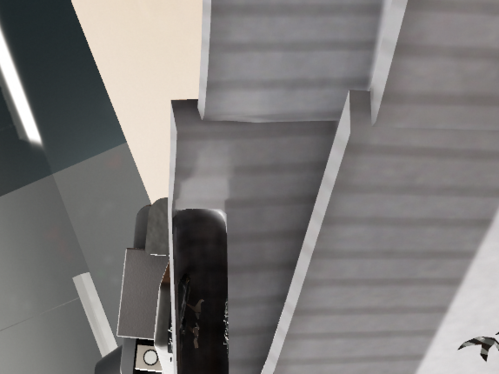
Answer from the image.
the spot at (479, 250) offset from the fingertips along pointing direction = 19 millimeters
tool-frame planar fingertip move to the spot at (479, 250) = Right by 43 millimeters, up by 8 millimeters
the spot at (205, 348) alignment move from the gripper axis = Left by 9 millimeters, down by 33 millimeters
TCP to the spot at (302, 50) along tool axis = 38 millimeters
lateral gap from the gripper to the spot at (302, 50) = Right by 11 millimeters
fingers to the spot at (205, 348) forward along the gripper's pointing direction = 38 millimeters
